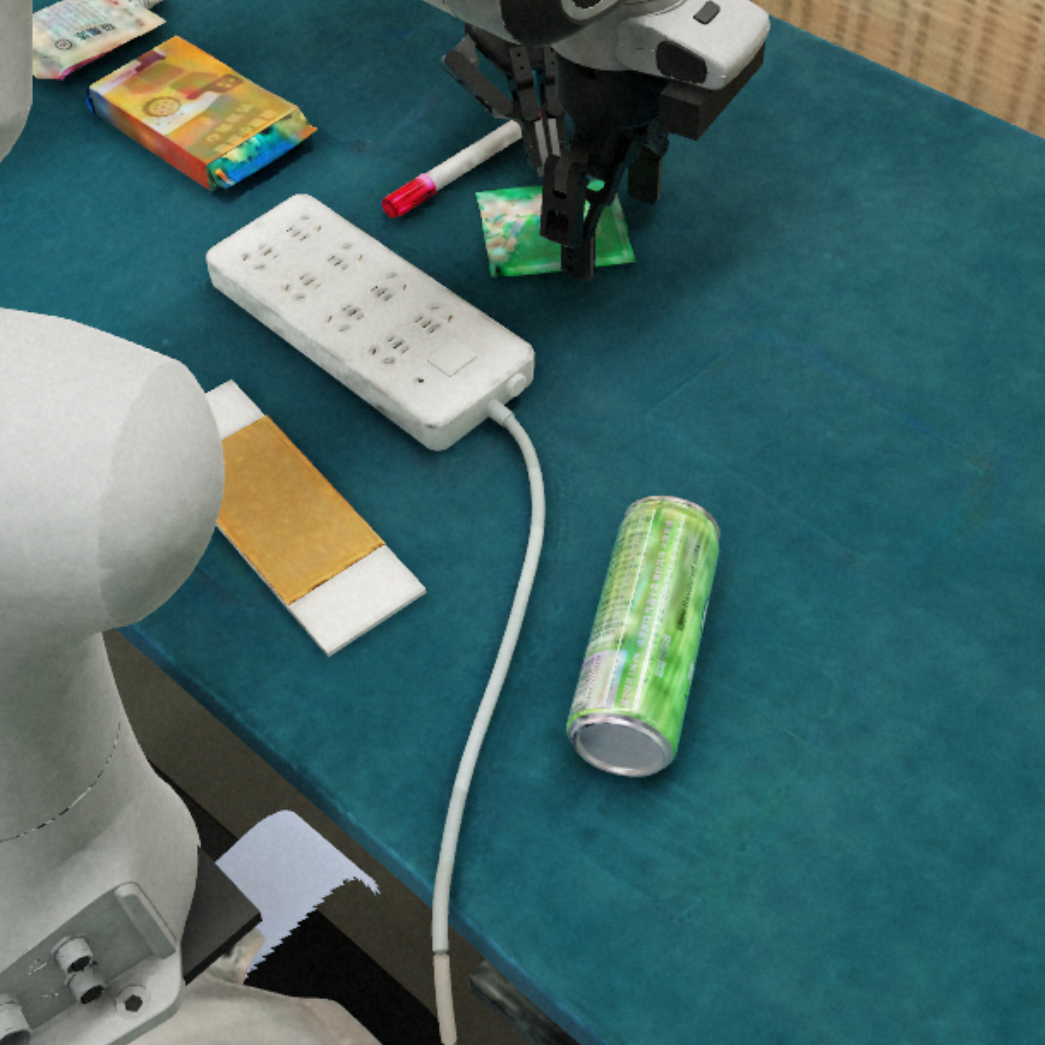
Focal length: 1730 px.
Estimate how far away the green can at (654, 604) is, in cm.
93.5
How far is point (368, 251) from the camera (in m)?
1.138
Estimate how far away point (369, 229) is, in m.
1.195
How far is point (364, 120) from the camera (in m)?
1.280
